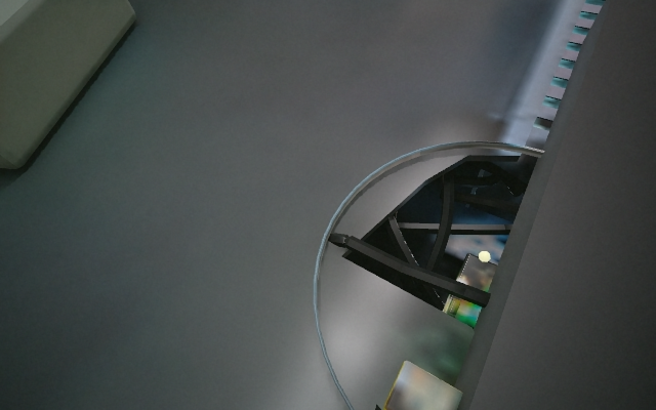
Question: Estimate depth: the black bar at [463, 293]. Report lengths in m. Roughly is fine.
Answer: 0.08 m.

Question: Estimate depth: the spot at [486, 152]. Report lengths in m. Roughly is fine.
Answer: 0.11 m.

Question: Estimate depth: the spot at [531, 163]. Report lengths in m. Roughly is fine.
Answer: 0.12 m.

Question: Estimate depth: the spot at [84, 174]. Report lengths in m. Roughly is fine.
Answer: 0.13 m.

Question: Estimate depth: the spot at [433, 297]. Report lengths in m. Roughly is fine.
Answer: 0.09 m.

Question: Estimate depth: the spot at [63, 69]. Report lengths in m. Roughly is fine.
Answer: 0.14 m.

